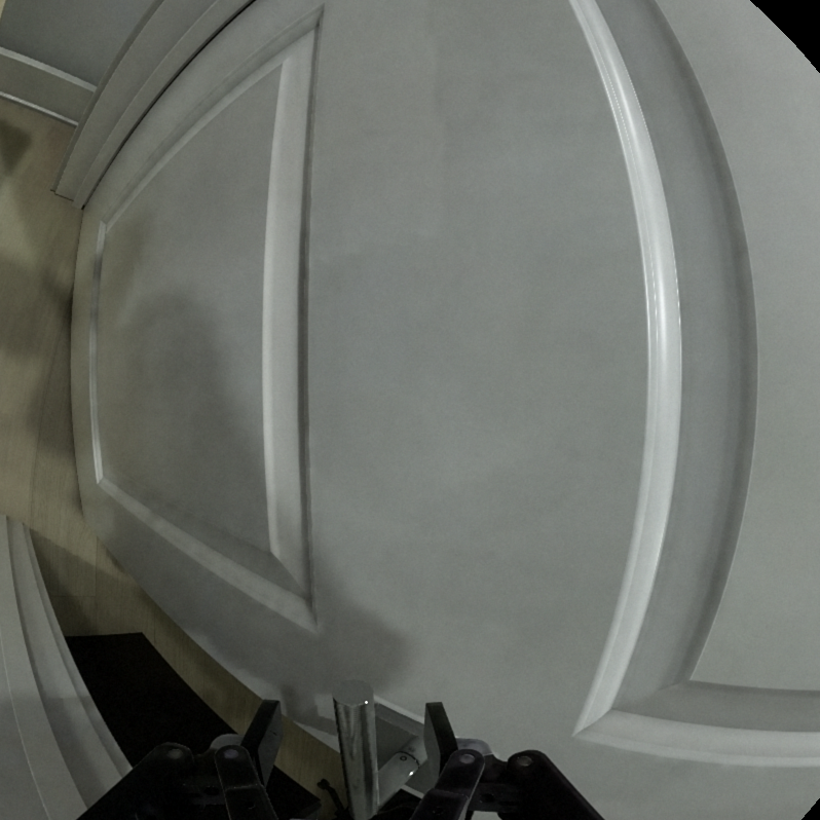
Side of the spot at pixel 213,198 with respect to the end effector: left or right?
left
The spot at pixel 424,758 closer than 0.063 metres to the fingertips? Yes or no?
no
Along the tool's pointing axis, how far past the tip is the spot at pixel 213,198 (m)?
0.119 metres
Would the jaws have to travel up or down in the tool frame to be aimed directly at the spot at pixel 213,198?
up
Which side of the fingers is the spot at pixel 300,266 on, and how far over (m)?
0.037 metres left
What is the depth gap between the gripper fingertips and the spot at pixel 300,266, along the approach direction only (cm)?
7.5 centimetres
